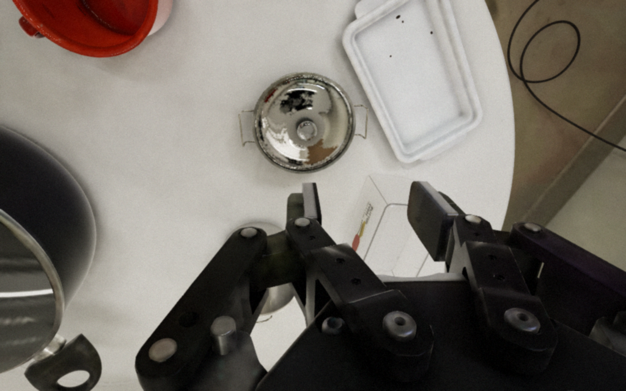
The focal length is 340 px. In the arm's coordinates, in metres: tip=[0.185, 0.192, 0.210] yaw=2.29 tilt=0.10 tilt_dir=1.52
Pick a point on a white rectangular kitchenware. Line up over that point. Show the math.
White rectangular kitchenware: pixel (438, 90)
Going straight down, the gripper lands at: (314, 106)
Offset right in the picture ≈ 0.139 m
Offset up in the picture ≈ 0.004 m
Picture right, in the arm's axes = (cos(yaw), sin(yaw)) = (cos(2.29), sin(2.29)) = (-0.659, 0.752)
Picture up, in the arm's axes = (-sin(yaw), cos(yaw)) = (-0.752, -0.659)
Move = offset right × picture right + offset up × picture up = 0.139 × (-0.659, 0.752) + 0.004 × (-0.752, -0.659) = (-0.095, 0.102) m
New position = tip + move = (0.185, 0.192) + (-0.095, 0.102) = (0.090, 0.294) m
Distance to move = √((-0.095)² + 0.102²) = 0.139 m
Lined up to begin with (within 0.02 m)? 0.139 ≥ 0.02, so no
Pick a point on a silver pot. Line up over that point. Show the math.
Silver pot: pixel (277, 165)
Going straight down, the gripper lands at: (314, 106)
Offset right in the picture ≈ -0.034 m
Offset up in the picture ≈ -0.060 m
Picture right, in the arm's axes = (cos(yaw), sin(yaw)) = (cos(2.29), sin(2.29)) = (-0.659, 0.752)
Picture up, in the arm's axes = (-sin(yaw), cos(yaw)) = (-0.752, -0.659)
Move = offset right × picture right + offset up × picture up = -0.034 × (-0.659, 0.752) + (-0.060) × (-0.752, -0.659) = (0.068, 0.014) m
New position = tip + move = (0.185, 0.192) + (0.068, 0.014) = (0.253, 0.206) m
Distance to move = √(0.068² + 0.014²) = 0.069 m
Lined up to begin with (within 0.02 m)? 0.069 ≥ 0.02, so no
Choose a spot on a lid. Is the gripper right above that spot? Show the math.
Lid: pixel (285, 131)
Going straight down, the gripper lands at: (314, 106)
Offset right in the picture ≈ -0.027 m
Offset up in the picture ≈ -0.023 m
Picture right, in the arm's axes = (cos(yaw), sin(yaw)) = (cos(2.29), sin(2.29)) = (-0.659, 0.752)
Picture up, in the arm's axes = (-sin(yaw), cos(yaw)) = (-0.752, -0.659)
Move = offset right × picture right + offset up × picture up = -0.027 × (-0.659, 0.752) + (-0.023) × (-0.752, -0.659) = (0.035, -0.005) m
New position = tip + move = (0.185, 0.192) + (0.035, -0.005) = (0.220, 0.187) m
Distance to move = √(0.035² + (-0.005)²) = 0.035 m
Lined up (within 0.02 m)? 0.035 ≥ 0.02, so no
